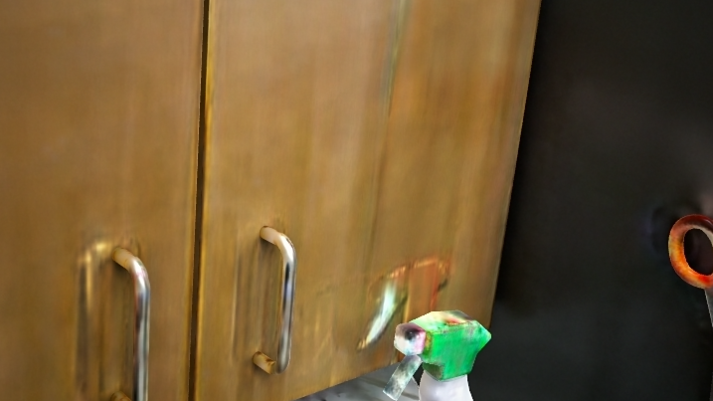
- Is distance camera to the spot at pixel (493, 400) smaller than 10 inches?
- no
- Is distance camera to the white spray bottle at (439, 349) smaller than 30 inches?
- yes
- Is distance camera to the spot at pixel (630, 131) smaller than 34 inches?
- yes
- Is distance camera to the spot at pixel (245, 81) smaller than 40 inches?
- yes
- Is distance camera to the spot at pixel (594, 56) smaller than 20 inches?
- no
